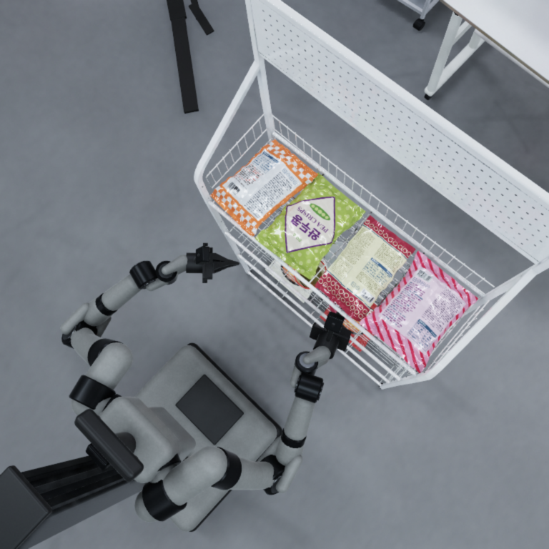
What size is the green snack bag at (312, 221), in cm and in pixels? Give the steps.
Real size ≈ 21.8 cm
Opposite edges: (282, 259), (338, 190)
Apparent size = sqrt((338 - 282)^2 + (259 - 190)^2) = 89 px
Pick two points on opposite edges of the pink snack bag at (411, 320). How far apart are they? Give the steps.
Real size ≈ 21.9 cm
Opposite edges: (390, 347), (448, 275)
Apparent size = sqrt((448 - 390)^2 + (347 - 275)^2) = 92 px
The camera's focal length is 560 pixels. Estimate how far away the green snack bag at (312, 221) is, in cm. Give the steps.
Distance from the camera = focal length * real size / apparent size = 560 * 21.8 / 89 = 137.2 cm
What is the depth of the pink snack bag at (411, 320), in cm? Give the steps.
Distance from the camera = focal length * real size / apparent size = 560 * 21.9 / 92 = 133.3 cm
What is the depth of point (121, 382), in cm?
221.5
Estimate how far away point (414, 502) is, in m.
2.03
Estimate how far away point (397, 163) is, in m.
2.32
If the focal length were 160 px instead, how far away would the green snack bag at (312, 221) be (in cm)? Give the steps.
Distance from the camera = focal length * real size / apparent size = 160 * 21.8 / 89 = 39.2 cm
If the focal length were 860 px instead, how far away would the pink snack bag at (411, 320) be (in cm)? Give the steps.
Distance from the camera = focal length * real size / apparent size = 860 * 21.9 / 92 = 204.7 cm
